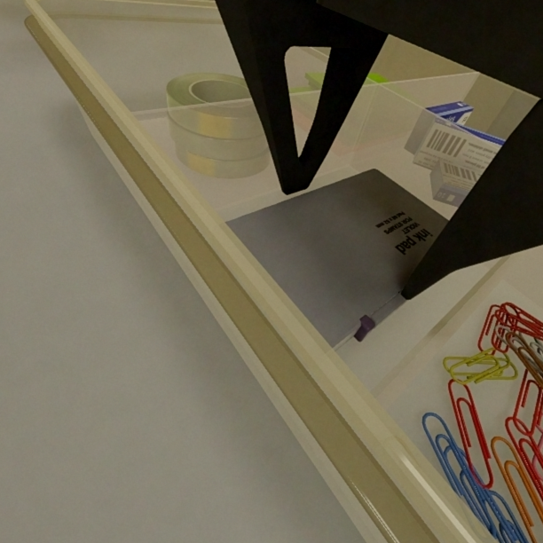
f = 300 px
As far as I can tell, point (511, 35) is 37 millimeters from the camera.
The range from the camera to point (57, 303) is 104 millimeters.
The distance from point (506, 360) to point (224, 466) is 100 millimeters.
Depth-wise, of point (259, 28) and point (506, 360), the nearer is point (259, 28).
